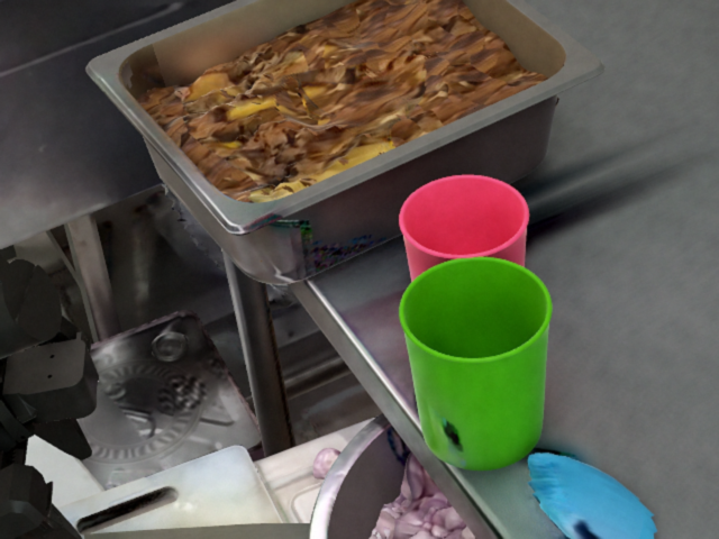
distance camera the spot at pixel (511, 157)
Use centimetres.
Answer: 141 cm
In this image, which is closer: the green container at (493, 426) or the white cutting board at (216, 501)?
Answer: the green container
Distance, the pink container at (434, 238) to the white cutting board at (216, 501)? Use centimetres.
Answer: 32 cm
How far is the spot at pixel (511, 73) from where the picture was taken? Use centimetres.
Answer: 145 cm
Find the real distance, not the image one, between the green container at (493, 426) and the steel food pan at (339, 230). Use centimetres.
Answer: 23 cm
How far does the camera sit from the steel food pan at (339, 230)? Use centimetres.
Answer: 135 cm
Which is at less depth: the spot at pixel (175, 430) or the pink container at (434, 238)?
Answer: the pink container at (434, 238)
